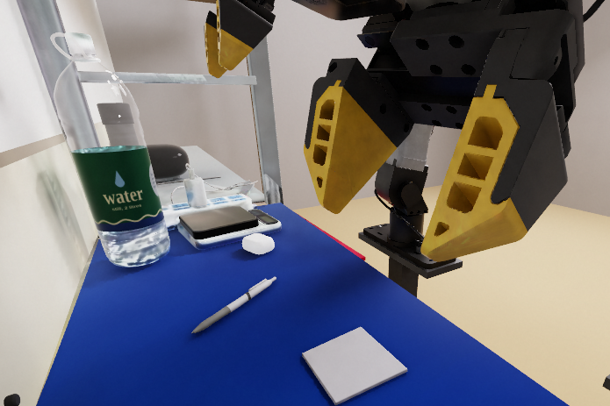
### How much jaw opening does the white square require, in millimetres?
80

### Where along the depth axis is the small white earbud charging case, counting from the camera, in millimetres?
587

